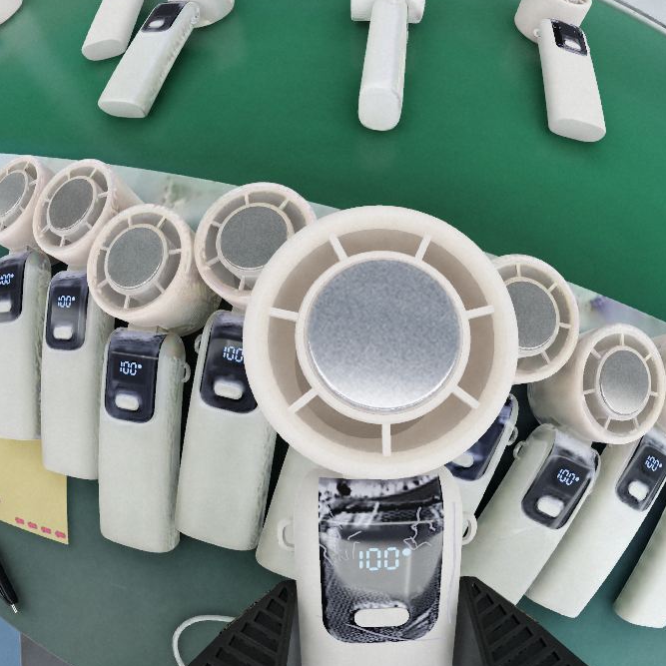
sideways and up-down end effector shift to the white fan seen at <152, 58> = Left: 15 cm; up: 22 cm
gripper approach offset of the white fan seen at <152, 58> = 21 cm
